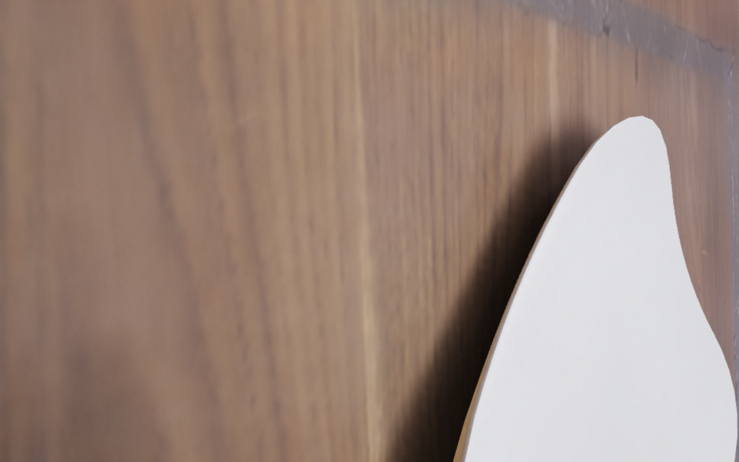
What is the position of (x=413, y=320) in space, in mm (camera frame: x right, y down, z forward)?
(11, 22, 212)

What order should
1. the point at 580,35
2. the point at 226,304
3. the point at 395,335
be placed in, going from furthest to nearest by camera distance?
the point at 580,35 > the point at 395,335 > the point at 226,304

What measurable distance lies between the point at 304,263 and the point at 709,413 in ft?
0.869

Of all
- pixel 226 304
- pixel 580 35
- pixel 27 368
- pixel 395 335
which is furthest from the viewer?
pixel 580 35

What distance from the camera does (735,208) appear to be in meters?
0.481

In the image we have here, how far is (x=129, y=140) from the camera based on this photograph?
0.142 m

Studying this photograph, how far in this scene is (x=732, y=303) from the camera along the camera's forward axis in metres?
0.475

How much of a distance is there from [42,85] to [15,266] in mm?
28

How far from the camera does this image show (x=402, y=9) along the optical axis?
0.683ft

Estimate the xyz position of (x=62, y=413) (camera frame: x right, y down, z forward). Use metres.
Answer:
(-0.048, 0.028, 0.132)

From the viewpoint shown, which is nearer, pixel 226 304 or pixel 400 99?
pixel 226 304

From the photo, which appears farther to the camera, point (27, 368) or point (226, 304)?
point (226, 304)

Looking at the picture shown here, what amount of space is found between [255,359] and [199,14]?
66 mm

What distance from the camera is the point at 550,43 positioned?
0.914ft

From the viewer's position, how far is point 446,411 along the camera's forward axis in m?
0.225

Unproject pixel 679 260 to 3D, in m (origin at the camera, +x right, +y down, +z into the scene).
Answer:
(0.123, 0.012, 0.338)

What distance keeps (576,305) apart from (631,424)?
0.246ft

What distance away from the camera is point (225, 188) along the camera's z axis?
0.525ft

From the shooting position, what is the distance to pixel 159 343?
147mm

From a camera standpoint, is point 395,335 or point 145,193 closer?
point 145,193

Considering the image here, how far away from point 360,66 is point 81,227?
0.083 metres

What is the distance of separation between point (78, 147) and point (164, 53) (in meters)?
0.025

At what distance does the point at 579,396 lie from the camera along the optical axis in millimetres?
293
